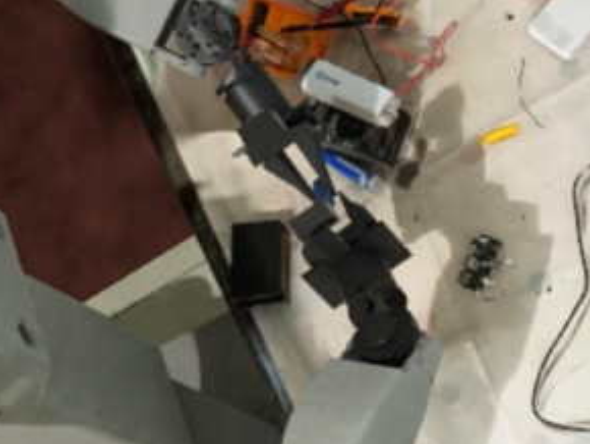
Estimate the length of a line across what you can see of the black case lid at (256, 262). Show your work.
True span ≈ 9.0 cm
Edges: (256, 222), (256, 297)
Span in the image = 297 - 222 = 75 px
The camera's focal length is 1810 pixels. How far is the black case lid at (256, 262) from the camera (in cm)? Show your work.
Depth = focal length · true span / span in the image = 1810 · 9.0 / 75 = 217.2 cm
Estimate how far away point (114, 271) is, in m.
3.048
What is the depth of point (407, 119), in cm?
208.6
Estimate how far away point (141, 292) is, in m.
3.030
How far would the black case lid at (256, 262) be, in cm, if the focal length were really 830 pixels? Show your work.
Depth = focal length · true span / span in the image = 830 · 9.0 / 75 = 99.6 cm
